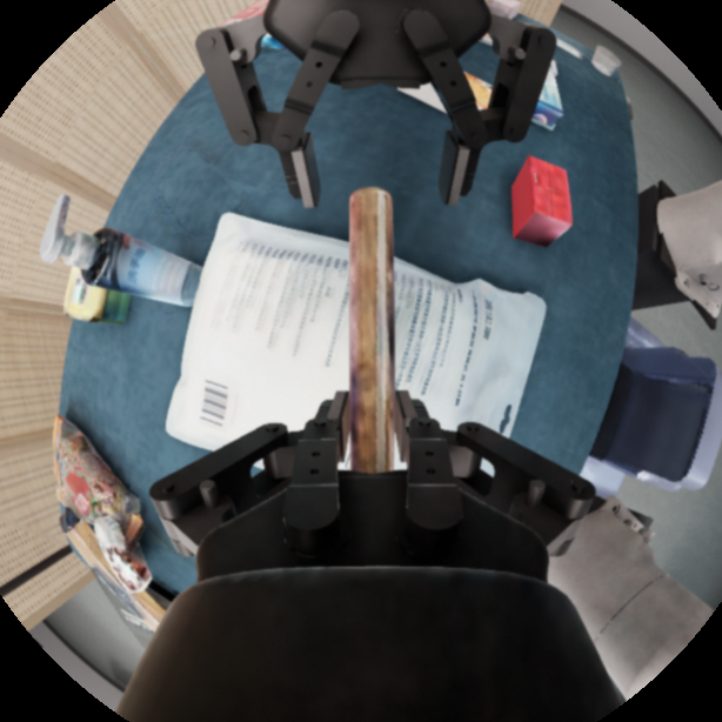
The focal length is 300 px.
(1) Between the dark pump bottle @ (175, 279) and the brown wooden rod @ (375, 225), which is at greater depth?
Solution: The dark pump bottle
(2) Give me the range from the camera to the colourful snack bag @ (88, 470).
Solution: 26 centimetres
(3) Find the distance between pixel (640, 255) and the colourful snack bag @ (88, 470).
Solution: 83 centimetres
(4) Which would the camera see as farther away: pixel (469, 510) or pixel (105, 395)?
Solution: Pixel (105, 395)
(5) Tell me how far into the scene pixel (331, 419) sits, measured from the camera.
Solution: 12 centimetres
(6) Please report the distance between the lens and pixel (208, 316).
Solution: 23 centimetres
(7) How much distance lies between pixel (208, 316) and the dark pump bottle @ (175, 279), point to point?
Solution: 5 centimetres
